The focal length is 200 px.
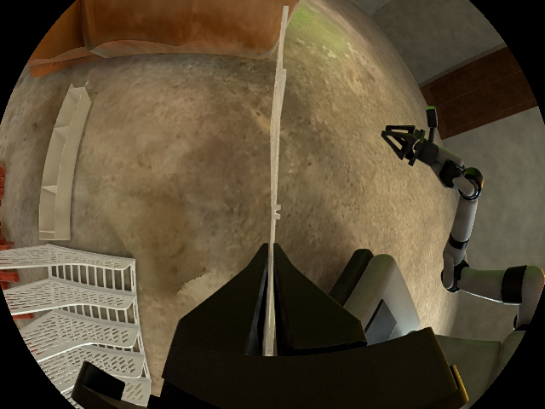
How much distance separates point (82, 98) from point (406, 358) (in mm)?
629

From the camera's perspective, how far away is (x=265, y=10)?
316 mm

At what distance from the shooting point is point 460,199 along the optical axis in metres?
0.310

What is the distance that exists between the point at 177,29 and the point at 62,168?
431mm

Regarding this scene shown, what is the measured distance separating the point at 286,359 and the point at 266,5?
58.0 centimetres

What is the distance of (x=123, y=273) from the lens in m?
0.324

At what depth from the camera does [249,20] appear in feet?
1.134

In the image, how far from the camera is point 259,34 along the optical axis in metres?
0.410

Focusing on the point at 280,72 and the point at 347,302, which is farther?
the point at 347,302

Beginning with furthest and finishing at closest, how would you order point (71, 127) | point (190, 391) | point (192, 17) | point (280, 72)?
point (192, 17), point (71, 127), point (280, 72), point (190, 391)

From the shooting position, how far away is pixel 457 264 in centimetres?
35.2

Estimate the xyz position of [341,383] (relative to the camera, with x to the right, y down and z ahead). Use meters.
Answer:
(0.015, 0.038, 0.028)

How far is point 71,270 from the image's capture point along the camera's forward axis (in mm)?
256

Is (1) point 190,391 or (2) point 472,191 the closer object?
(1) point 190,391

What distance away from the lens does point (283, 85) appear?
4.23 inches

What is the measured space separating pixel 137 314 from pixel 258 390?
46.8cm

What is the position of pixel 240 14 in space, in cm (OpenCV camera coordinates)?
(-7.9, -47.1, 31.8)
